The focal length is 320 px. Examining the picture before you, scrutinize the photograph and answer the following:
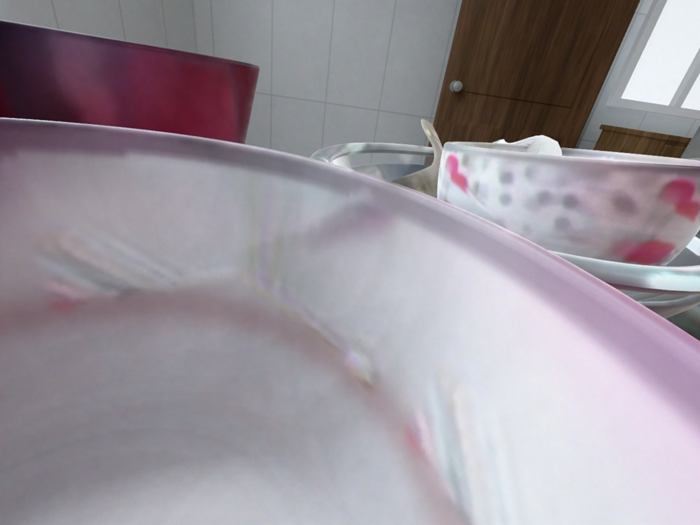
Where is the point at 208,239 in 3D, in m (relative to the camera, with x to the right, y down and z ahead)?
(-0.035, -0.006, 0.080)

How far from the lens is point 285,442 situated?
7.9 cm

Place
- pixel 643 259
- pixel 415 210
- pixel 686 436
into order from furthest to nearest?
1. pixel 643 259
2. pixel 415 210
3. pixel 686 436

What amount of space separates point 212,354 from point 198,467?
0.03m

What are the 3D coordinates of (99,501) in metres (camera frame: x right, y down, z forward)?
(-0.052, 0.050, 0.067)

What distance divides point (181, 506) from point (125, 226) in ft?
0.21

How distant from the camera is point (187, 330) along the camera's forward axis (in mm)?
87

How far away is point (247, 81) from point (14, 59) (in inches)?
3.78

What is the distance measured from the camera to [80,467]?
7.2 centimetres

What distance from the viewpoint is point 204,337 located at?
0.09 metres

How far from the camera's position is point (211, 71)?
0.15 meters

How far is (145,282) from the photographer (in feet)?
0.27

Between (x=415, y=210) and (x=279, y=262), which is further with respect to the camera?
(x=279, y=262)

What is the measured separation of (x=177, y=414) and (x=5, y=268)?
1.99 inches

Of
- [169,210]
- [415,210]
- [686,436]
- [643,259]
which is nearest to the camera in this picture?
[686,436]

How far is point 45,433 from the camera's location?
0.07 metres

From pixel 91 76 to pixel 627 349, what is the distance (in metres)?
0.16

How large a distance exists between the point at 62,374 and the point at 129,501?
35 mm

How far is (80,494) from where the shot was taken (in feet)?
0.22

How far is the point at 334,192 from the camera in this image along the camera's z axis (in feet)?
0.21

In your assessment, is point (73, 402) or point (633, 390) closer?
point (633, 390)

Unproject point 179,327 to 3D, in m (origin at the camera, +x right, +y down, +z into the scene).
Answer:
(-0.046, 0.017, 0.087)
